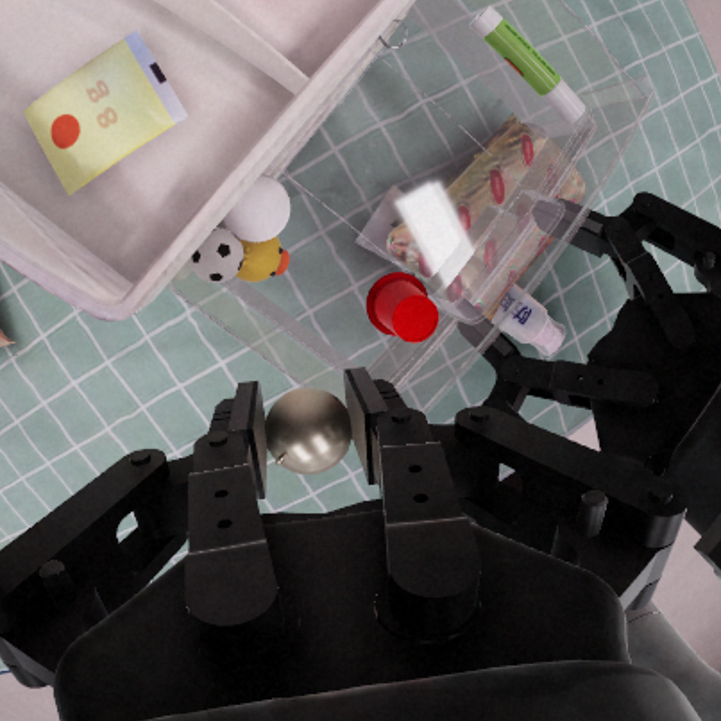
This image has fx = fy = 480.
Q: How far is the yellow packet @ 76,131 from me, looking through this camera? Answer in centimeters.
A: It's 12 cm away.
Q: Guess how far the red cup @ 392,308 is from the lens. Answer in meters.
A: About 0.20 m.
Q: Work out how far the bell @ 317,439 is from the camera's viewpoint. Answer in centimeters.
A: 14 cm from the camera.
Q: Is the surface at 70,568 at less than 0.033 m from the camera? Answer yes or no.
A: No
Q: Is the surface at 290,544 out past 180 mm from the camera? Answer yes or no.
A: No
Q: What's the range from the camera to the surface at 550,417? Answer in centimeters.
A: Its depth is about 43 cm.
